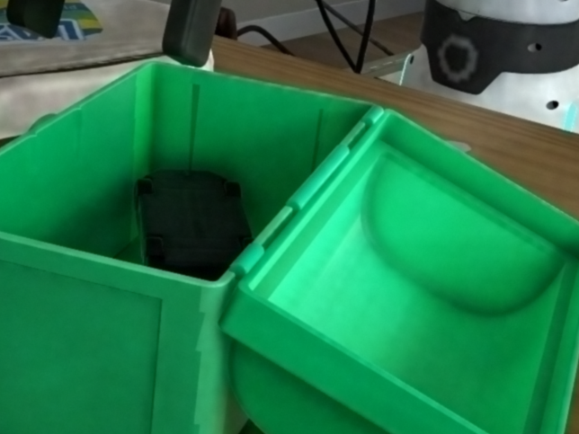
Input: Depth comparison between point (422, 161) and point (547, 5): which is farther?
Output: Point (547, 5)
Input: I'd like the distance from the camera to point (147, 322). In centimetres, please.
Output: Approx. 26.2 centimeters
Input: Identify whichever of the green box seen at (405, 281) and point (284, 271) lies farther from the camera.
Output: The green box seen at (405, 281)
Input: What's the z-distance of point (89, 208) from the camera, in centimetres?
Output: Approx. 35.9 centimeters
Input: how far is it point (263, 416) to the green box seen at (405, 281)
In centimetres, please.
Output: Approx. 10.5 centimeters
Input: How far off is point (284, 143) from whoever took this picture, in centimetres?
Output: Approx. 38.3 centimeters
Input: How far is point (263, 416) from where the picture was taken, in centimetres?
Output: Approx. 27.5 centimeters
